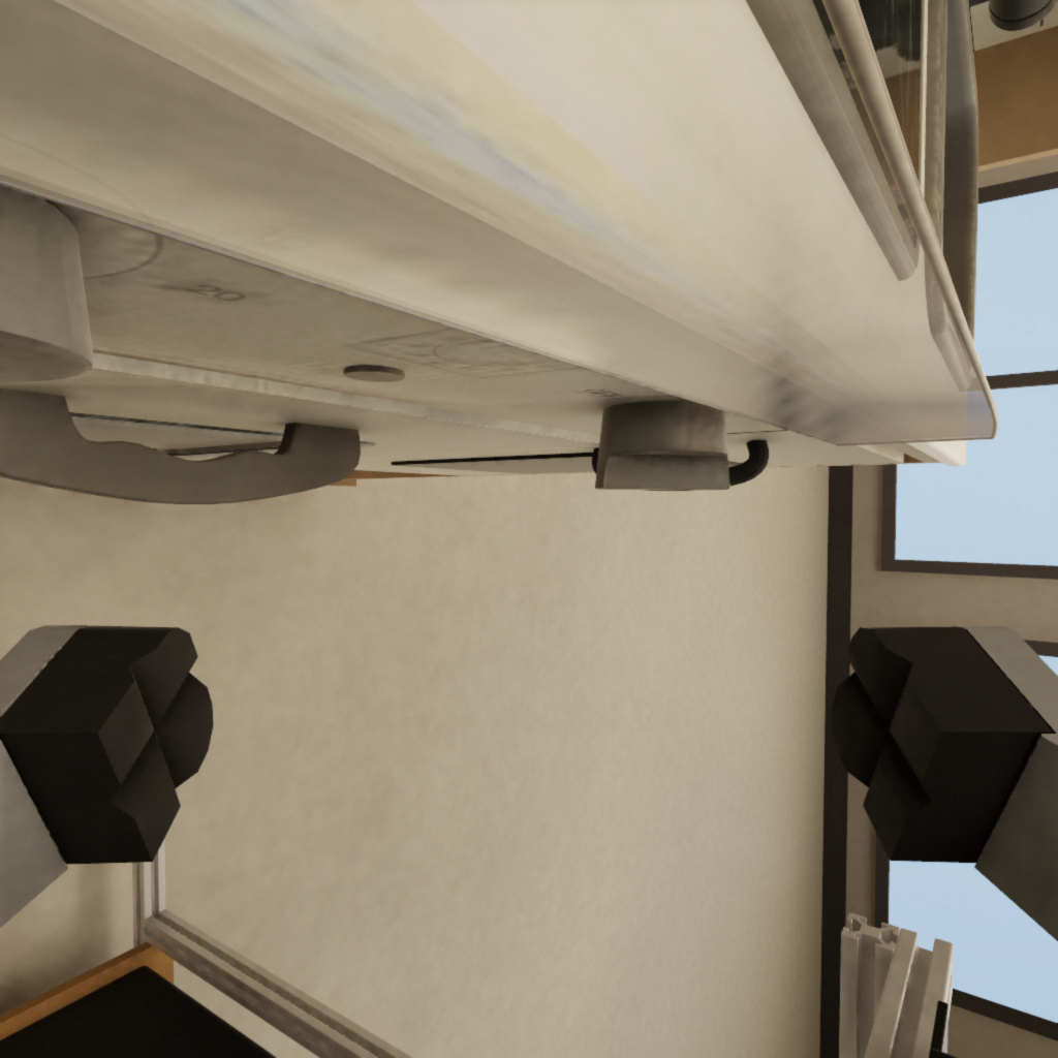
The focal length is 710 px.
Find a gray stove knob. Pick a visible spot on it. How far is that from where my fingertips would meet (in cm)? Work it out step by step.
Where the fingertips would meet: at (522, 664), depth ≈ 8.1 cm
Gray stove knob: at (644, 440), depth ≈ 20.3 cm
Forward = object depth − fingertip depth = 20.3 − 8.1 = 12.2 cm
Right of the fingertips ≈ 3.4 cm
Down from the fingertips ≈ -4.1 cm
Total distance = √(forward² + right² + down²) = √(12.2² + 3.4² + (-4.1)²) = 13.3 cm
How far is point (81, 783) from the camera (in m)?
0.064
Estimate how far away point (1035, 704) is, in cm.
6.4
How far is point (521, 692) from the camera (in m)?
1.246
